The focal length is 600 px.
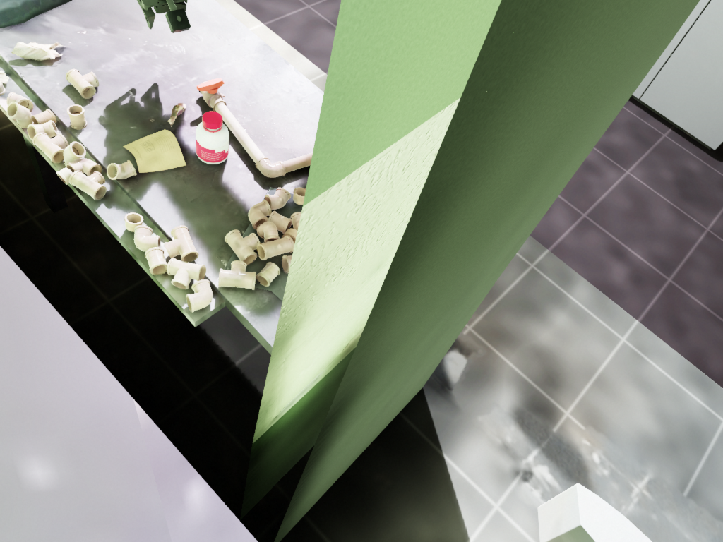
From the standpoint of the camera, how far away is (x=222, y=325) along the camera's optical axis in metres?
1.951

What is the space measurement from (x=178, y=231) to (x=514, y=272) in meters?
1.482

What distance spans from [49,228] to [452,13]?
1.875m

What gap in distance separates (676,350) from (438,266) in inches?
78.77

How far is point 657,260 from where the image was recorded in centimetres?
252.7

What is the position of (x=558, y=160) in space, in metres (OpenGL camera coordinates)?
(0.264, 0.149, -0.809)

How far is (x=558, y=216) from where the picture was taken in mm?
2559

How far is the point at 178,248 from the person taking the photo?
118.9cm

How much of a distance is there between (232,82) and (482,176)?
118.4cm

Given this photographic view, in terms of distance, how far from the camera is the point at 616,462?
195.7 centimetres

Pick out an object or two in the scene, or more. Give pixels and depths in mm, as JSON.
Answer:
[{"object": "tee pipe fitting", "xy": [181, 269], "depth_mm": 1168}, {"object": "crumpled paper", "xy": [37, 50], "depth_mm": 1421}, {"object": "pipe bend", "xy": [118, 171], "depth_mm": 1252}]

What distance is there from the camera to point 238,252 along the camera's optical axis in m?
1.211

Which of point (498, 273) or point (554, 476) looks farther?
point (554, 476)

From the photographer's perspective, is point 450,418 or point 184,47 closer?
point 184,47

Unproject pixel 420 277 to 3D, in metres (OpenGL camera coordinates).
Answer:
(0.059, -0.007, -0.597)

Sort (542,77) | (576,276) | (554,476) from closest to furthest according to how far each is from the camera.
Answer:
(542,77) → (554,476) → (576,276)

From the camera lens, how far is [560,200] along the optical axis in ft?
8.594

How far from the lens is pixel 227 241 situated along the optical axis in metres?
1.228
